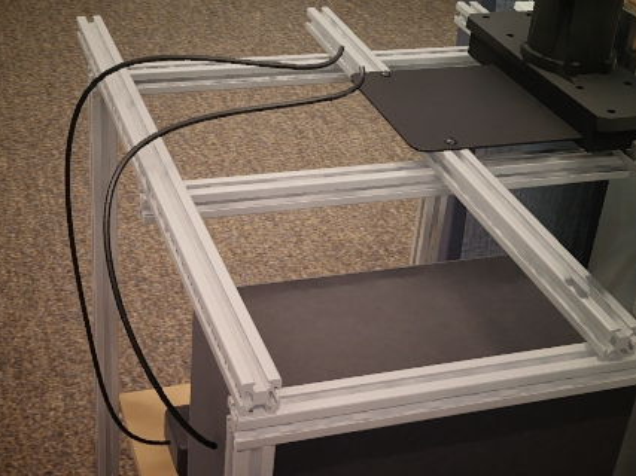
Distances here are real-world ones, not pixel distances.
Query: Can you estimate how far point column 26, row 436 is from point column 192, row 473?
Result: 498 millimetres
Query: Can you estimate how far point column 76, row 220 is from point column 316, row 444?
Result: 1071 millimetres
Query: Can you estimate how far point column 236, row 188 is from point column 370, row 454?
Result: 191 millimetres
